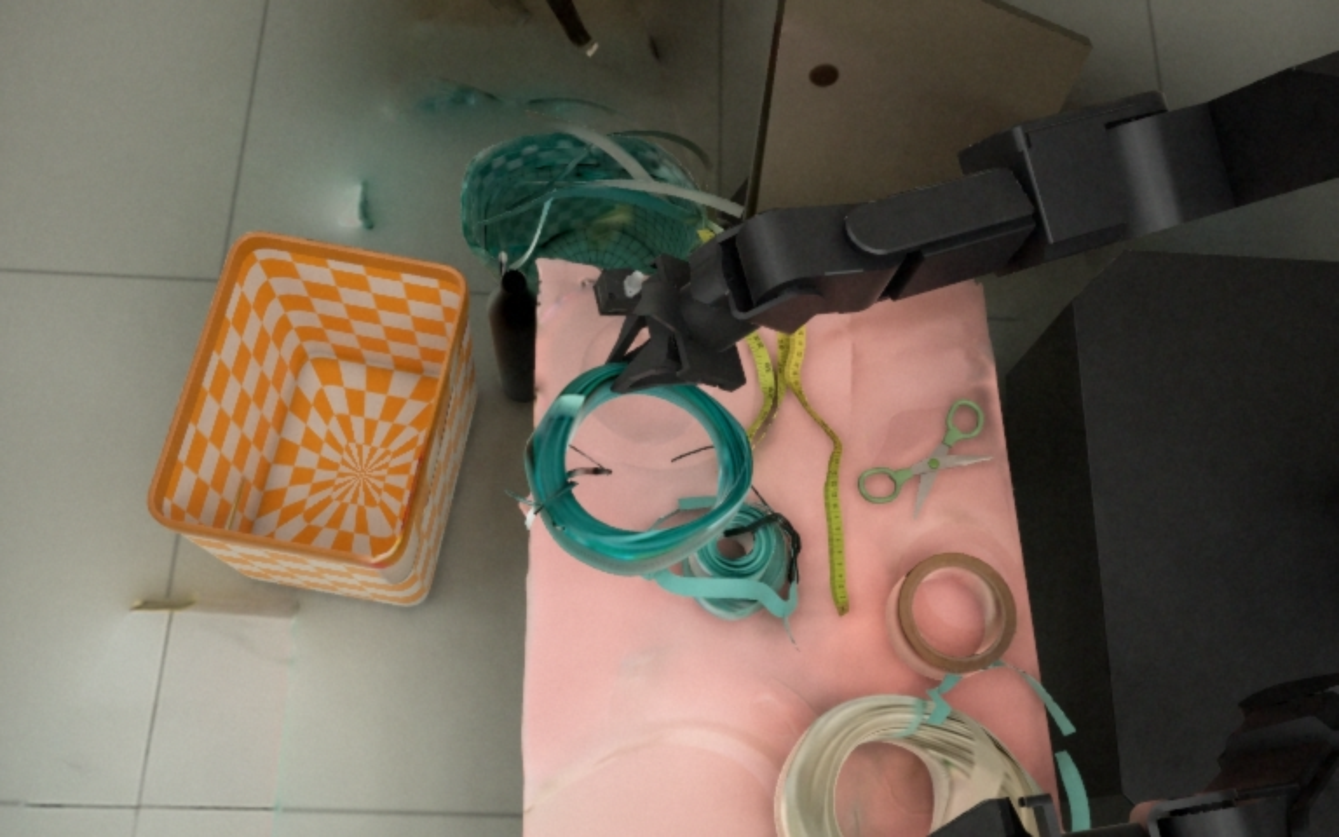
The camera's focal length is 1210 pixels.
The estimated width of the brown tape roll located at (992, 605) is eleven centimetres.
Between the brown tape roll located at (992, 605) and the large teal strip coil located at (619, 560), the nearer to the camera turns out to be the large teal strip coil.
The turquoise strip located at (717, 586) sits ninety-eight centimetres from the camera.
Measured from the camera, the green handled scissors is one hundred ten centimetres away.
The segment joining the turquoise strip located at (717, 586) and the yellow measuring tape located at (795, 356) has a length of twenty-five centimetres.
